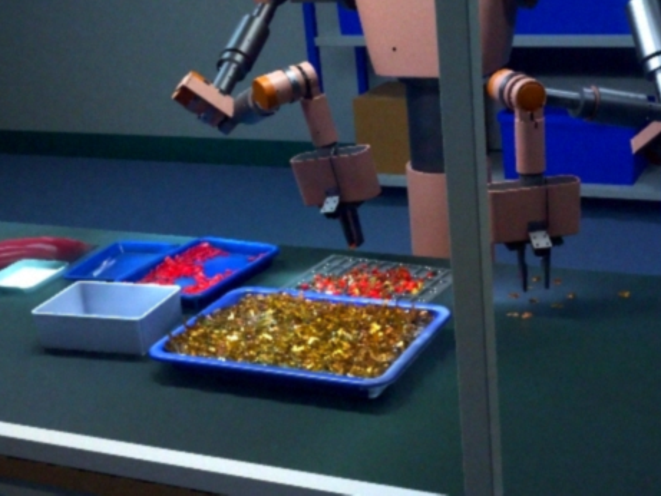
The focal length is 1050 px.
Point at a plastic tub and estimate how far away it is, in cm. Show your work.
Pixel: (66, 321)
Endpoints: (31, 313), (181, 321)
Apparent size = √((181 − 31)² + (321 − 313)²) = 150 px
Actual size ≈ 21.8 cm
Distance = focal length × actual size / apparent size = 1050 × 21.8 / 150 = 152.6 cm
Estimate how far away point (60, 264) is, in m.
1.915
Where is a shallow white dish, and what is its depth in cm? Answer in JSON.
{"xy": [15, 281], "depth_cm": 187.2}
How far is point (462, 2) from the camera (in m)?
0.861
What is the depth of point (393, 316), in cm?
154.8
